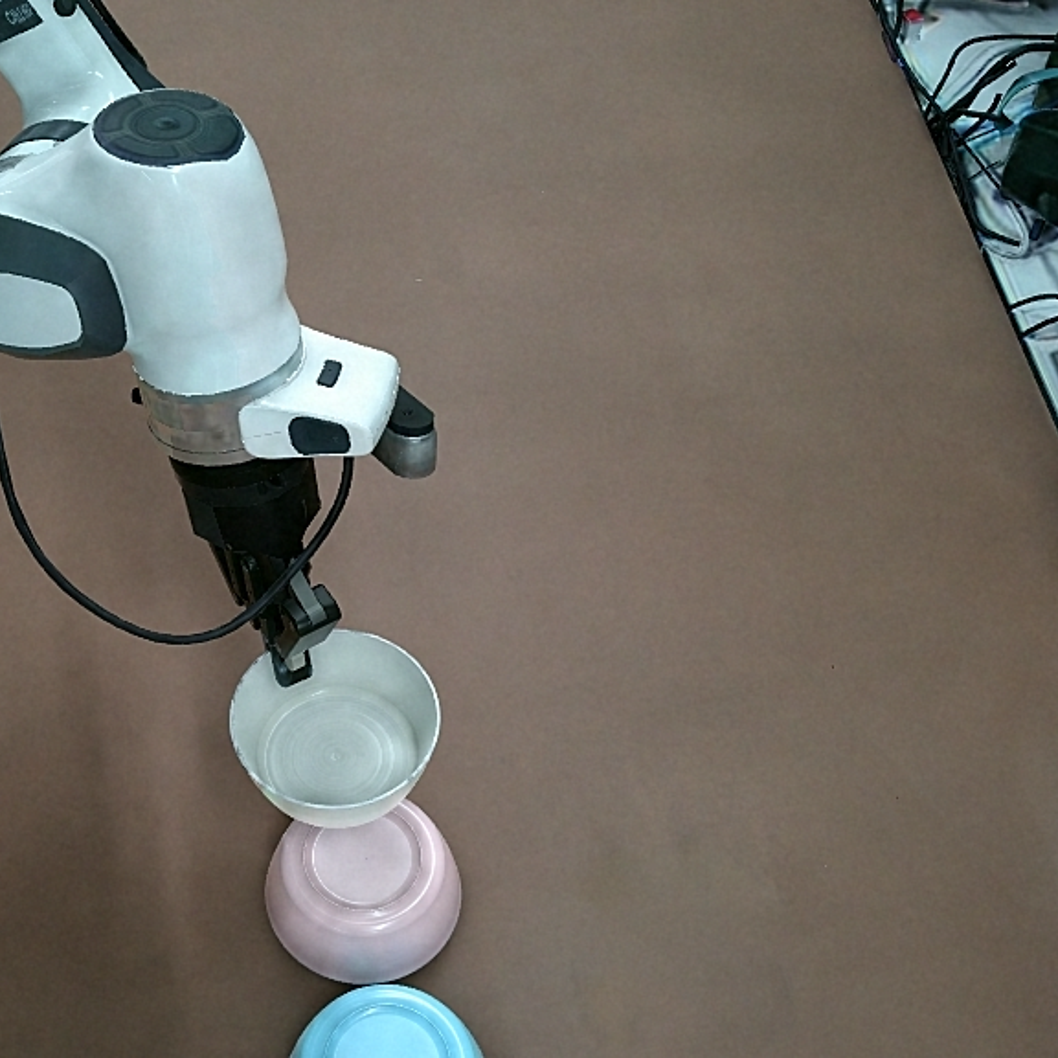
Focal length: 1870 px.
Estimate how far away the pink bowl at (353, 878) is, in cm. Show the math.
Actual span ≈ 11.6 cm
Edges: (268, 914), (459, 878)
Apparent span = √((459 - 268)² + (914 - 878)²) = 194 px
Distance from the camera = focal length · actual span / apparent span = 1870 · 11.6 / 194 = 111.8 cm
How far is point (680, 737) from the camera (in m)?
1.188
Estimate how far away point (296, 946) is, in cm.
110.4
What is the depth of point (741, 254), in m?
1.433
